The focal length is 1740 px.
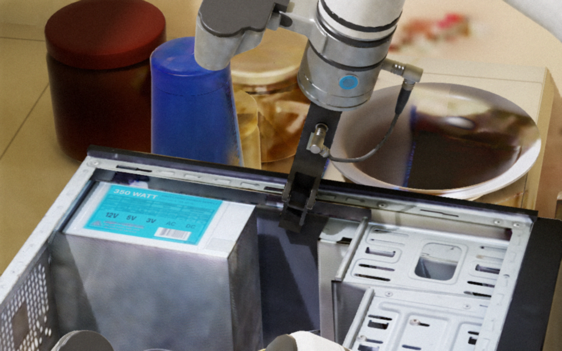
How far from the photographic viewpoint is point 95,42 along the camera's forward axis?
1.64 meters

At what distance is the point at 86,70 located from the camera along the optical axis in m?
1.64

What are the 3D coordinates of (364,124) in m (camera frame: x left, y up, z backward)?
(-0.082, 0.050, -1.707)

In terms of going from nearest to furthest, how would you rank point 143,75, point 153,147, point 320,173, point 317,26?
1. point 317,26
2. point 320,173
3. point 153,147
4. point 143,75

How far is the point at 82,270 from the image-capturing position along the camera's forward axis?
1.33 m

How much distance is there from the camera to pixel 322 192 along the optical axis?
133.1 centimetres

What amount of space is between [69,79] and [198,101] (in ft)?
0.78

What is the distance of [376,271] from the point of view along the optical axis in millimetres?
1267

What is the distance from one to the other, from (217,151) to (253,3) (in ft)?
0.99

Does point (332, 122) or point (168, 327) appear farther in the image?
point (168, 327)

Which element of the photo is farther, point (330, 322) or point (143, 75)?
point (143, 75)

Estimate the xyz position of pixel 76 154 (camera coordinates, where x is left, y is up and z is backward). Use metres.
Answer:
(0.199, 0.021, -1.694)

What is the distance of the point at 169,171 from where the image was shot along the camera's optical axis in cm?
136.1

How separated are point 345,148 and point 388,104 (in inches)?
3.42

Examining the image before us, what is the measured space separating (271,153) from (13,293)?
45.9 cm

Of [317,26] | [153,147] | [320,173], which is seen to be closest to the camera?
[317,26]

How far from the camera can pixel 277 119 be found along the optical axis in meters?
1.66

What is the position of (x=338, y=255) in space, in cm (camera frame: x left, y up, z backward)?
(-4.3, -6.0, -130.5)

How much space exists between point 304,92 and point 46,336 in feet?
0.97

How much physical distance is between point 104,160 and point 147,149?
31.5 centimetres

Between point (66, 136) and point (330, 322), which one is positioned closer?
point (330, 322)

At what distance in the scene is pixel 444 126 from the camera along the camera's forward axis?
67.94 inches

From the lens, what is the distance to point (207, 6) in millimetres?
1183
